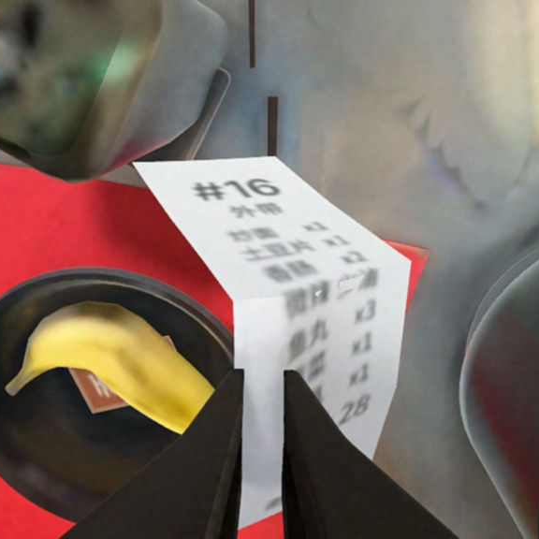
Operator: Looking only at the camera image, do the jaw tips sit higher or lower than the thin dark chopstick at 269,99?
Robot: lower
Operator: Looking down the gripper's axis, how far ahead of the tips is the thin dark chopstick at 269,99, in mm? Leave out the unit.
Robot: 238
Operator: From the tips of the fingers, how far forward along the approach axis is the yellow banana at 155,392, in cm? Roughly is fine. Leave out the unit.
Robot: 18
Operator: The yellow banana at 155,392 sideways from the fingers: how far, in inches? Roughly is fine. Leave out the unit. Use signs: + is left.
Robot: 3
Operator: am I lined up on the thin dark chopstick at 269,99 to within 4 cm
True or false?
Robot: true
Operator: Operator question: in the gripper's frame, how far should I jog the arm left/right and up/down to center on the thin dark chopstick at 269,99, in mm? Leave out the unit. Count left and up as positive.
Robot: -2, 18
